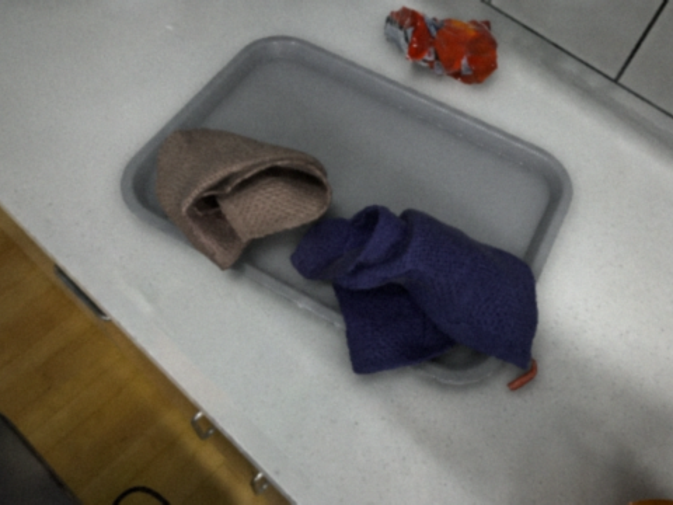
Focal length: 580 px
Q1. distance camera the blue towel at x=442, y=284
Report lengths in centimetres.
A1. I'd estimate 48.5cm.

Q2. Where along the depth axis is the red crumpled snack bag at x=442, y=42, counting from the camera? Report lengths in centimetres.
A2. It's about 67.7cm away.

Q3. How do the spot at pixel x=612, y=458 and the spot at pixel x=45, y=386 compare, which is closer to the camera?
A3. The spot at pixel x=612, y=458 is nearer the lens.

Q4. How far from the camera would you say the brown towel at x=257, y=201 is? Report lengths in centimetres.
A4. The brown towel at x=257, y=201 sits about 52.8cm away.

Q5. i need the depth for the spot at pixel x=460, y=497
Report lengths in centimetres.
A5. The camera is 46.7cm from the spot at pixel x=460, y=497.

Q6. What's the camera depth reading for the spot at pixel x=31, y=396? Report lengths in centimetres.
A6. Its depth is about 132.0cm.

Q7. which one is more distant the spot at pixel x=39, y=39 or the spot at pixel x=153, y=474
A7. The more distant is the spot at pixel x=153, y=474.

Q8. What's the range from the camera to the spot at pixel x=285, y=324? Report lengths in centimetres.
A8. 53.4cm from the camera.

